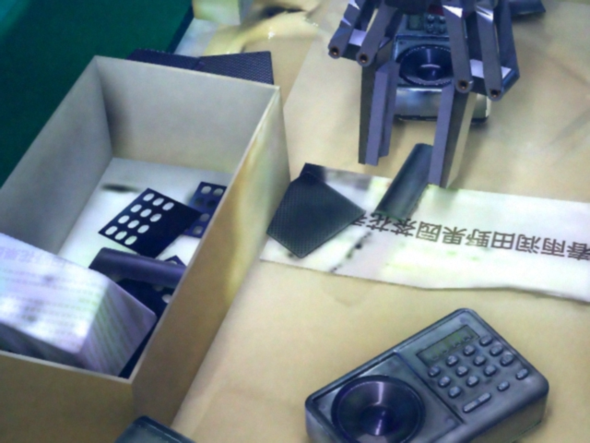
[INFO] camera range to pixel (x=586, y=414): 63 cm
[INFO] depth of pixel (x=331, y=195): 75 cm
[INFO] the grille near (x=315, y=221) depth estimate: 73 cm
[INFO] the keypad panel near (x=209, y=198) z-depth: 75 cm
